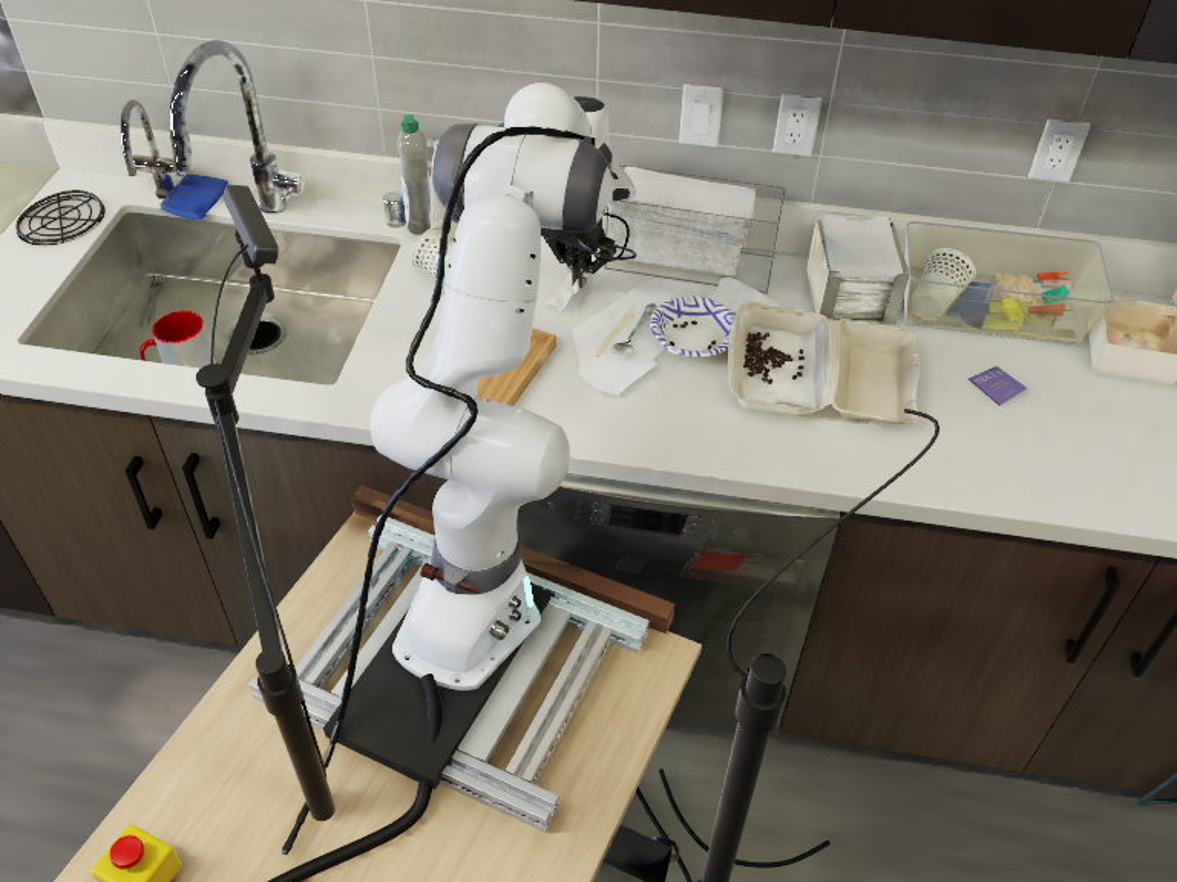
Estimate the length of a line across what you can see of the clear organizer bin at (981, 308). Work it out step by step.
Actual size ≈ 34.8 cm
Opposite edges: (909, 273), (1112, 295)
Apparent size = √((1112 − 909)² + (295 − 273)²) = 204 px
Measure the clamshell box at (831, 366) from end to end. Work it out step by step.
Actual size ≈ 31.9 cm
Opposite edges: (728, 352), (919, 378)
Apparent size = √((919 − 728)² + (378 − 352)²) = 193 px
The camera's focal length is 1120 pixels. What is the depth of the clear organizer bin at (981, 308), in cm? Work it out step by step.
Depth = focal length × actual size ÷ apparent size = 1120 × 34.8 ÷ 204 = 191.1 cm
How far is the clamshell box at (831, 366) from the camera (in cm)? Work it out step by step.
Depth = focal length × actual size ÷ apparent size = 1120 × 31.9 ÷ 193 = 185.1 cm
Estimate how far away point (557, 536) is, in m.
1.901
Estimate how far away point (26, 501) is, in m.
2.144
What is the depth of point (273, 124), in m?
2.130
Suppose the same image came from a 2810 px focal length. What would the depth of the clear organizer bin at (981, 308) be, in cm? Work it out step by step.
Depth = focal length × actual size ÷ apparent size = 2810 × 34.8 ÷ 204 = 479.4 cm
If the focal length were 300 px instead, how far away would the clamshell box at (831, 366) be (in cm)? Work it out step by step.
Depth = focal length × actual size ÷ apparent size = 300 × 31.9 ÷ 193 = 49.6 cm
